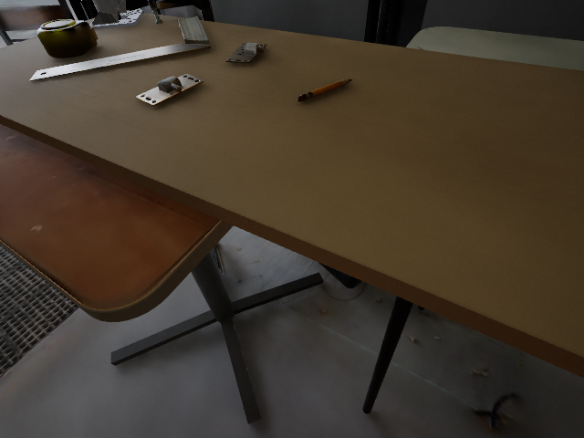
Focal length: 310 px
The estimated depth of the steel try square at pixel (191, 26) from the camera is 53.8 cm.
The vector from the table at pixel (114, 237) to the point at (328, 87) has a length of 27.7 cm.
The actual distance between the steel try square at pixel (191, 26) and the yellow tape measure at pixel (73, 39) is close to 18.3 cm.
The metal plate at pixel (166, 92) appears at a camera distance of 37.7 cm.
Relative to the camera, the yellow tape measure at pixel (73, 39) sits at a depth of 47.7 cm.
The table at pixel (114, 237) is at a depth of 25.2 cm.
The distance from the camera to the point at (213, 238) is 25.4 cm.
